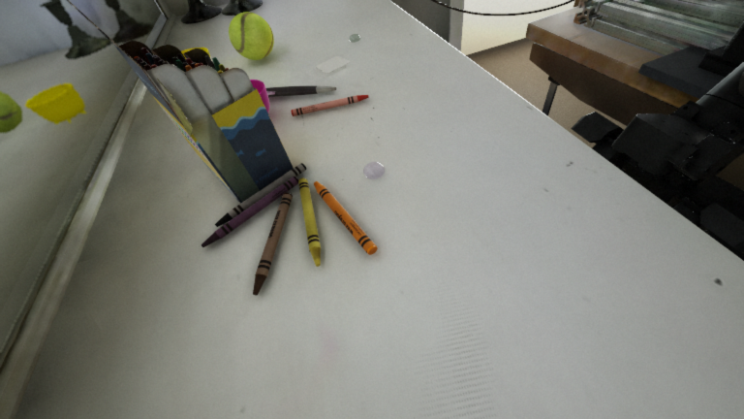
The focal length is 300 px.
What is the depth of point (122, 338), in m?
0.205
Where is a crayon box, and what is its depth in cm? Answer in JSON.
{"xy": [239, 152], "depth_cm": 24.3}
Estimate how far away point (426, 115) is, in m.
0.321
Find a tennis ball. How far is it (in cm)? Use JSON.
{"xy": [254, 36], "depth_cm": 43.7}
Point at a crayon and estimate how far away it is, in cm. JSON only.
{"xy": [330, 105], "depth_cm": 35.1}
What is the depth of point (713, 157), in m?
0.226
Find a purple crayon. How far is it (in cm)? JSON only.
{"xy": [226, 228], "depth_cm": 24.7}
